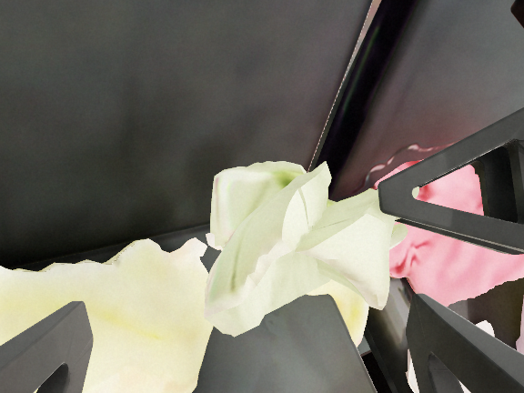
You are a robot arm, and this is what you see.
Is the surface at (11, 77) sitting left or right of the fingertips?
left
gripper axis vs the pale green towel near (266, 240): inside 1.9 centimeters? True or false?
false
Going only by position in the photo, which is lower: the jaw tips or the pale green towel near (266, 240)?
the jaw tips
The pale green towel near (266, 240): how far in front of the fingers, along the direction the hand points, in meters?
0.078 meters
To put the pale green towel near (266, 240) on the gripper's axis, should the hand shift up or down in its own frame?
down
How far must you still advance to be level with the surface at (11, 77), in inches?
7.4 inches
